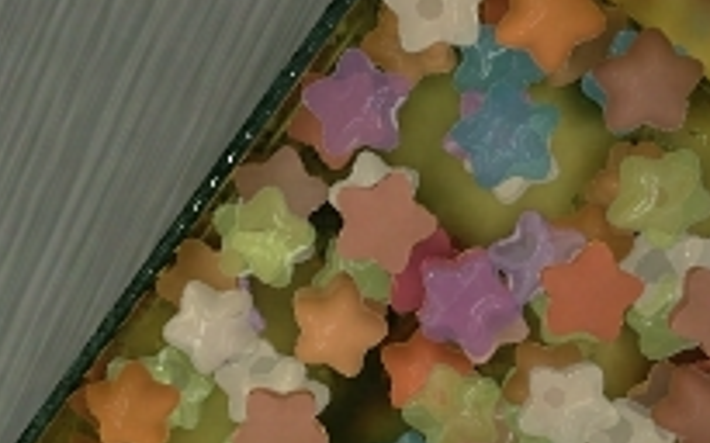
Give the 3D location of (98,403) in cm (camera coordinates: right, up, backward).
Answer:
(-5.4, -3.8, -14.3)

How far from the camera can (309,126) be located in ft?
0.47

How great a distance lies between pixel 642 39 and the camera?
0.13 metres

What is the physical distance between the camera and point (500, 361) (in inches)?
6.41

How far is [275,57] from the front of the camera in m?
0.15

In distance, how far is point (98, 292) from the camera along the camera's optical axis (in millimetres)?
159

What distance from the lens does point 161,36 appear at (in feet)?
0.48

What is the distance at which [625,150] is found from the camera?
5.86 inches

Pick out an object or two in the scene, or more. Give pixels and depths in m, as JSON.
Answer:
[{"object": "purple jelly star", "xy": [351, 95], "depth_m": 0.130}]

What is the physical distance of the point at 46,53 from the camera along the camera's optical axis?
0.15 metres
